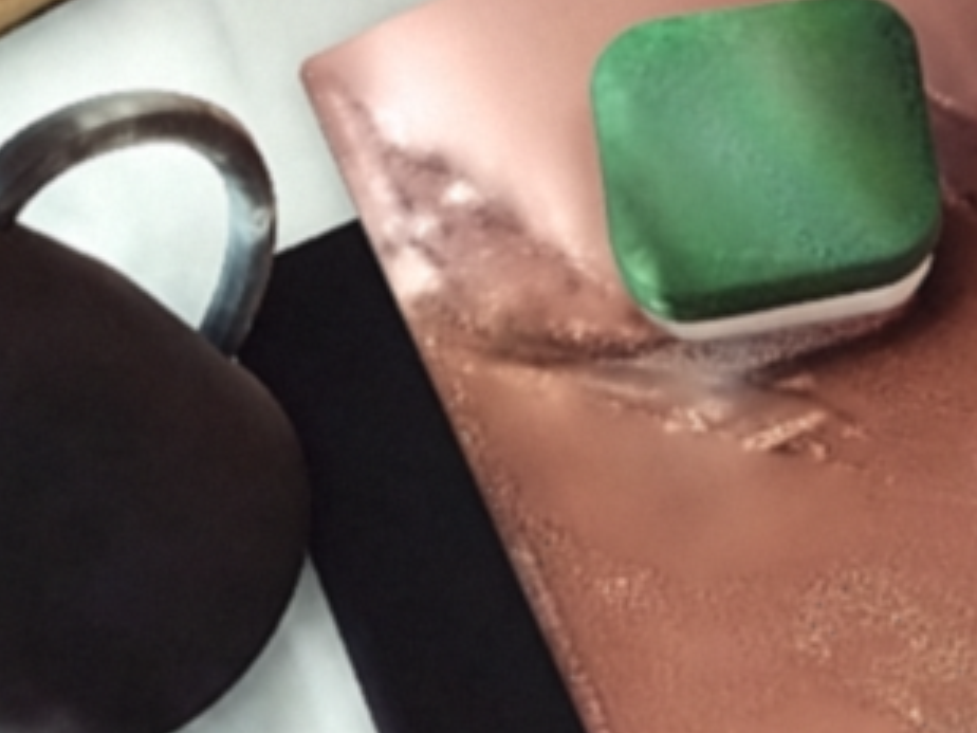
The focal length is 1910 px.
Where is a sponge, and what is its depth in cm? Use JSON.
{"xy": [781, 138], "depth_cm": 53.3}
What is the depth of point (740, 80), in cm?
53.8
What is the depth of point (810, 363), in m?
0.569
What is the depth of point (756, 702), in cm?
54.8
